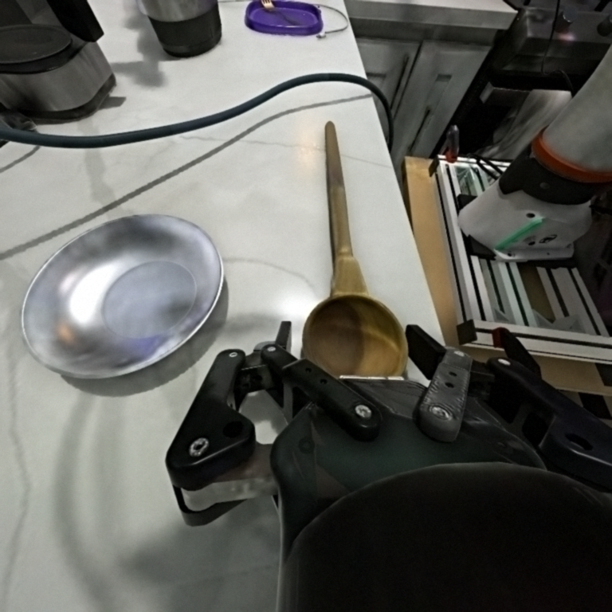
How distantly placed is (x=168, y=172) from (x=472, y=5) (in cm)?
100.5

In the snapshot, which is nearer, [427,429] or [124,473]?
[427,429]

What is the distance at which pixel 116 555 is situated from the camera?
0.115 meters

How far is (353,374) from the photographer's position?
152 millimetres

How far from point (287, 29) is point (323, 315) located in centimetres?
63.6

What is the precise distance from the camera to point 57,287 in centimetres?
16.0

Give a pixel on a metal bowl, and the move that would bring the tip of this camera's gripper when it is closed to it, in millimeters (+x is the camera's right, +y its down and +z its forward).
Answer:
[158,300], offset (-159, -22, 8)

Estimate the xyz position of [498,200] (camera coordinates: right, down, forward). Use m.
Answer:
(0.349, -0.191, 0.370)

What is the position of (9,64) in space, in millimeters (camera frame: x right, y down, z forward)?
(-339, -277, 234)

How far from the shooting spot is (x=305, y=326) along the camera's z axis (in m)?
0.146

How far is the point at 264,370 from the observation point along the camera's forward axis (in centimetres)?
10.5

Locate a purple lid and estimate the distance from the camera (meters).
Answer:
(260, 25), 0.419 meters

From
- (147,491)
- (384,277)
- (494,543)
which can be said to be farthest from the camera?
(384,277)

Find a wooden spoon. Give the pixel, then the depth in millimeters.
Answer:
(328,335), 165 millimeters

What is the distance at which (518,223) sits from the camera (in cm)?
35.9

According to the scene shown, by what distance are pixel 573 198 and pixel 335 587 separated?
21.01 inches

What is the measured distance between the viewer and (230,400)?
3.24 inches

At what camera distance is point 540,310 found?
0.411 meters

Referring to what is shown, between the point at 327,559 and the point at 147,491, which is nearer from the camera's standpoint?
the point at 327,559

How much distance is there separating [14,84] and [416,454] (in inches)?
20.02
